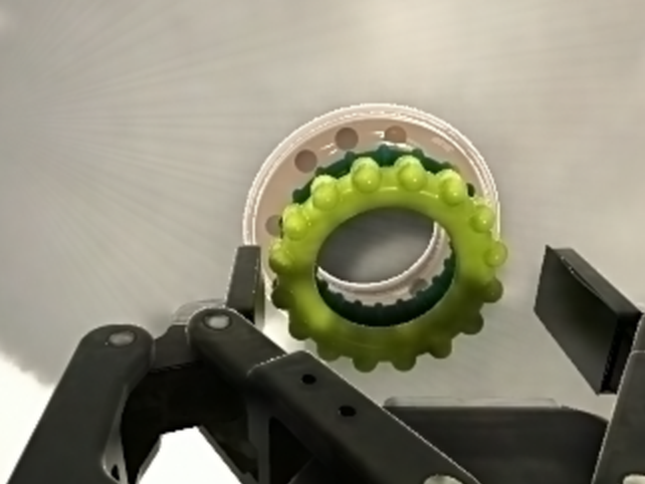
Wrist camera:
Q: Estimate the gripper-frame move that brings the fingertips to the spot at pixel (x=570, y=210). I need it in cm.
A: right by 6.7 centimetres, up by 0.4 centimetres, forward by 3.3 centimetres
